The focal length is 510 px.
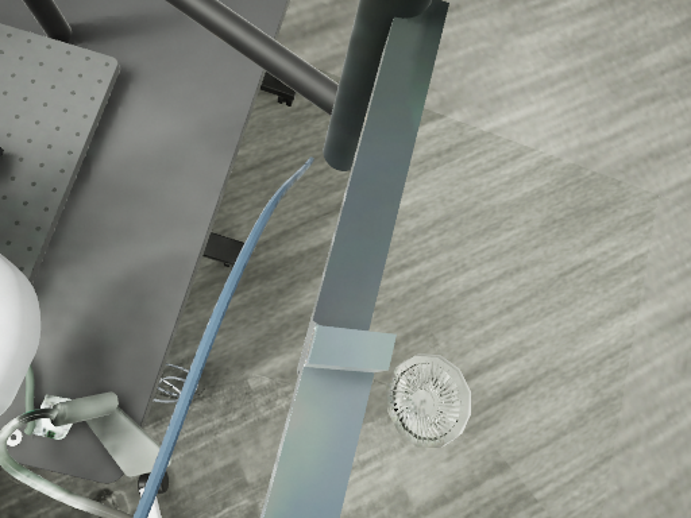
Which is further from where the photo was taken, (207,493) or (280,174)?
(280,174)

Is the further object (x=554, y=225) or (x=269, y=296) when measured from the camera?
(x=554, y=225)

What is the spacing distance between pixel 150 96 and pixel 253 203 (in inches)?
31.92

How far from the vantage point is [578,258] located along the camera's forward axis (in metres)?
1.612

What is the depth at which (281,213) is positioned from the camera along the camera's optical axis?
1508mm

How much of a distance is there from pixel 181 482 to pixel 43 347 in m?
0.867

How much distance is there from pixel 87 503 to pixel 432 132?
139.8cm

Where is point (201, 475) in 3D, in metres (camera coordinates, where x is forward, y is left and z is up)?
(1.338, 0.379, -0.571)

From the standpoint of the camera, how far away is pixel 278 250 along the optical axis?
4.874ft

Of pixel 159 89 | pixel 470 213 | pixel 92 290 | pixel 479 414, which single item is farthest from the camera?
pixel 470 213

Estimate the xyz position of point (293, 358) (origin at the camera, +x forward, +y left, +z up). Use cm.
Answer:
(143.0, 14.6, -27.9)

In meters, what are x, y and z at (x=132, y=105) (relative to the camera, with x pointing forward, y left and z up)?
(0.688, 0.288, 0.208)

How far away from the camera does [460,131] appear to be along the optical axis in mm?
1645

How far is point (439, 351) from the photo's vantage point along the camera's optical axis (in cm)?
149.1

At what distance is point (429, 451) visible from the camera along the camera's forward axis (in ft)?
4.693

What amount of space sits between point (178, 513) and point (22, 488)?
39.1cm

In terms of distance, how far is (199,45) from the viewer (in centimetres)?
72.1

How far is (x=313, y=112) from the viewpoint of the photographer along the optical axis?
1.587 m

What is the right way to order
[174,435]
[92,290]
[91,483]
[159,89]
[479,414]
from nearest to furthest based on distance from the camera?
[174,435], [92,290], [159,89], [91,483], [479,414]

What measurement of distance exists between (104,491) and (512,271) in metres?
1.291

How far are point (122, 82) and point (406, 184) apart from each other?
3.342 ft

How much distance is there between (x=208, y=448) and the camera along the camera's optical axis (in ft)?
4.439
